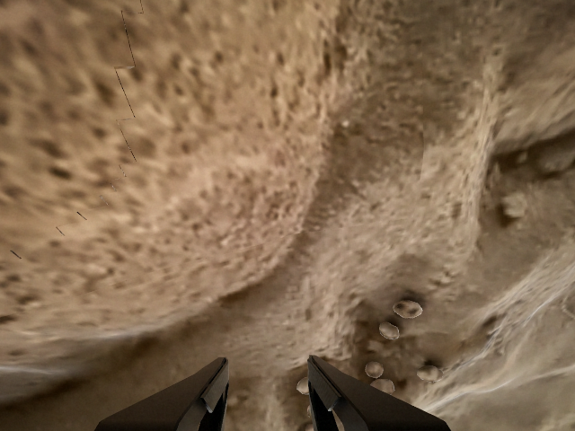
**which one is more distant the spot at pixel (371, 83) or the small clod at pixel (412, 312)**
The small clod at pixel (412, 312).

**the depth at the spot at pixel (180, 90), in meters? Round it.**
0.13 m.

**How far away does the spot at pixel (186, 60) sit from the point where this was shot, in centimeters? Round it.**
13 cm.

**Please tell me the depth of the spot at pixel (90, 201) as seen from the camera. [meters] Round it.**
0.13 m.

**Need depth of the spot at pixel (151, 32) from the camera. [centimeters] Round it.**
12 cm.

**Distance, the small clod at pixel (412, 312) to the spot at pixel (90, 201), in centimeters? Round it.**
28 cm.

